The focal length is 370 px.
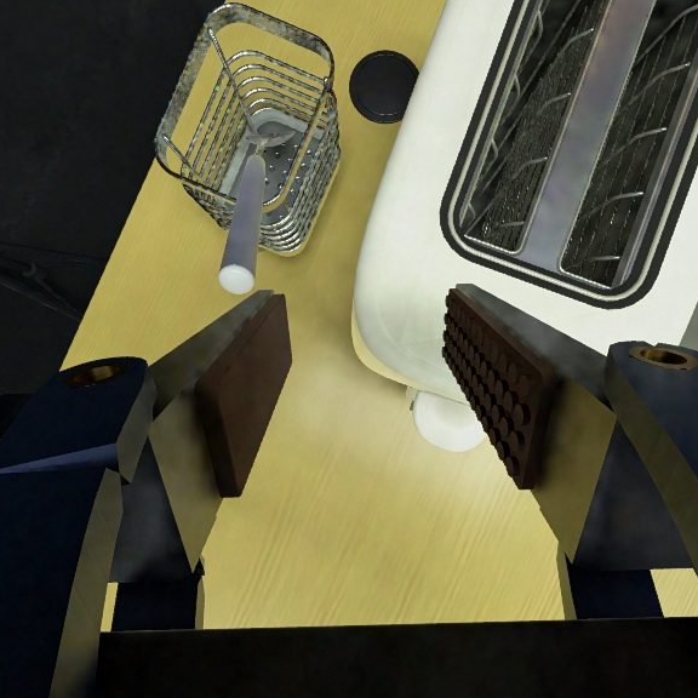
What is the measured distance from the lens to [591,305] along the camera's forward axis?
13.5cm

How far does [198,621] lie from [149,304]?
1.017 ft

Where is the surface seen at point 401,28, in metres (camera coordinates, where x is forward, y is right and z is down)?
(0.314, 0.045, -0.263)

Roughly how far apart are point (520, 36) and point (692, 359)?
0.530 feet

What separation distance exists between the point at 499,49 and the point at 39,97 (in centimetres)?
61.1

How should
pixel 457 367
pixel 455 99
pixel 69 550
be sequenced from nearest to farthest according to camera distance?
pixel 69 550
pixel 457 367
pixel 455 99

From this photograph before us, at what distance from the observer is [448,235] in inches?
5.42

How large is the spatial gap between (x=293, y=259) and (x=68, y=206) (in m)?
0.588

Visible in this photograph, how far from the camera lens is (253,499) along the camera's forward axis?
29.7 centimetres

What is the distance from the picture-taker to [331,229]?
307 mm

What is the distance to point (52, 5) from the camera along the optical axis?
16.98 inches

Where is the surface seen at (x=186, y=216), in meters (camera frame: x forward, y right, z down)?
(0.310, -0.133, -0.108)

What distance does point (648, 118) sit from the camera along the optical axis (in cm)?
16.6

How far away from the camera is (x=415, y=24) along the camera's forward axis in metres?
0.314

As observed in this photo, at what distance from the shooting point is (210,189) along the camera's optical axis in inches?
8.03

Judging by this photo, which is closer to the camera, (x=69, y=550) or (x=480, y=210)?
(x=69, y=550)

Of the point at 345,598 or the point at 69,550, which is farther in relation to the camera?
the point at 345,598
